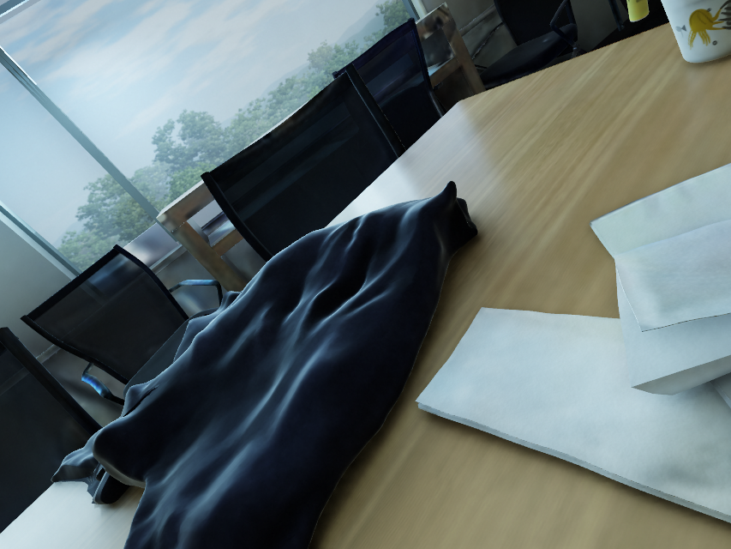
**what depth is the dark blue cloth at x=289, y=339 at**
422mm.

**From this vantage point, how far off is the chair at x=125, y=311?**
1829mm.

**Camera distance of the white folded paper at x=670, y=444?**
198mm.

